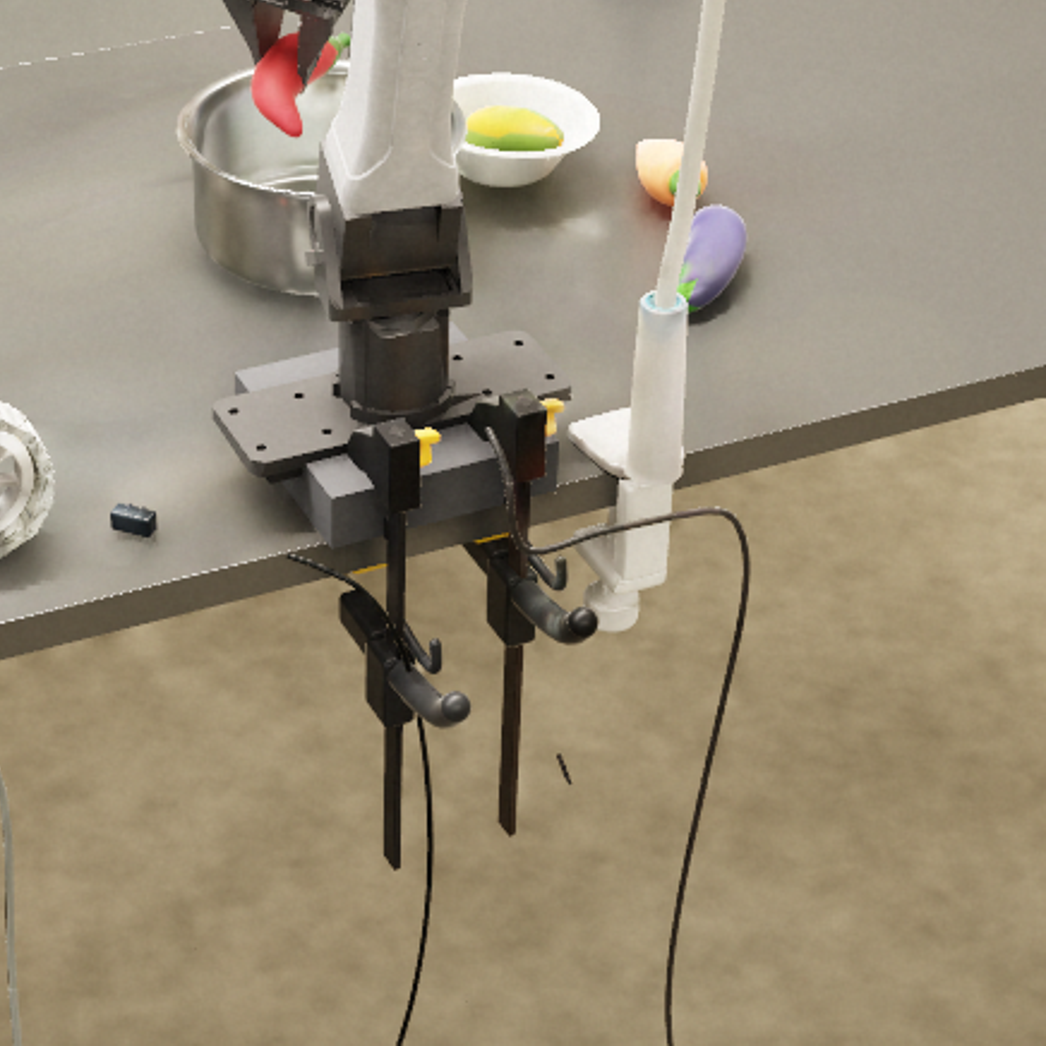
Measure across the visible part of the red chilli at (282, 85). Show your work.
Physical size: about 3.1 cm
Edges: (252, 85), (301, 85)
Apparent size = 301 - 252 = 49 px
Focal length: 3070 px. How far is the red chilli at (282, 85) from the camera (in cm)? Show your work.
Distance from the camera = focal length * physical size / apparent size = 3070 * 3.1 / 49 = 194.2 cm
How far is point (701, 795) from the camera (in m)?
1.918
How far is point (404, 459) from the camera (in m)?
1.654
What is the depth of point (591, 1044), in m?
2.414
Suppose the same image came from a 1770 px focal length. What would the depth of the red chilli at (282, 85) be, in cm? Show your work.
Distance from the camera = focal length * physical size / apparent size = 1770 * 3.1 / 49 = 112.0 cm
